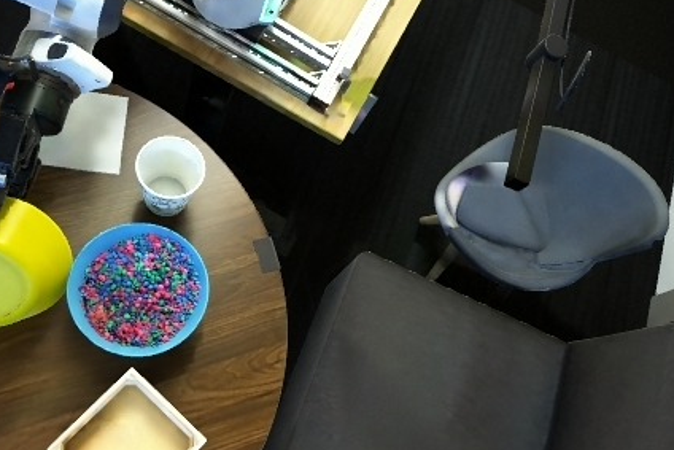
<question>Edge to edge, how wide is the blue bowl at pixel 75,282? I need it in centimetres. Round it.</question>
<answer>approx. 17 cm</answer>
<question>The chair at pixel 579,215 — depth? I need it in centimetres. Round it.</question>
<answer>approx. 182 cm</answer>
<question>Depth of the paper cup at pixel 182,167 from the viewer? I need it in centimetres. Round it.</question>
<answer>approx. 104 cm</answer>
